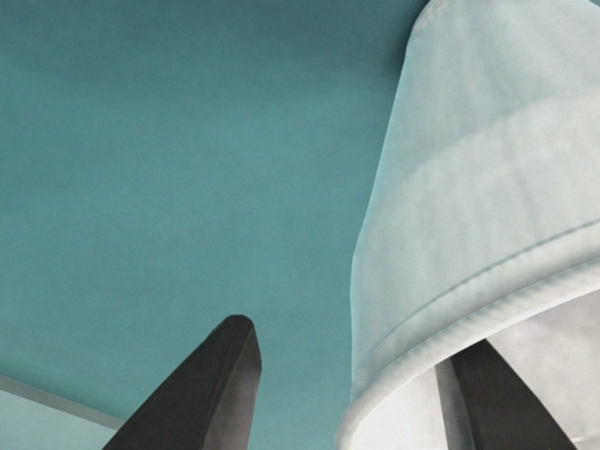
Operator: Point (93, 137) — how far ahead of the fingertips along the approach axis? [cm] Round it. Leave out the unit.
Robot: 6
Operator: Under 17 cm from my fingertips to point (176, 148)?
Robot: Yes
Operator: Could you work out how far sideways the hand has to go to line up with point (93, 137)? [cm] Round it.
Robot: 5 to the left
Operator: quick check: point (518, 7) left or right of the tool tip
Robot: right
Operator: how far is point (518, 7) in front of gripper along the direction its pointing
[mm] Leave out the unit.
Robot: 39
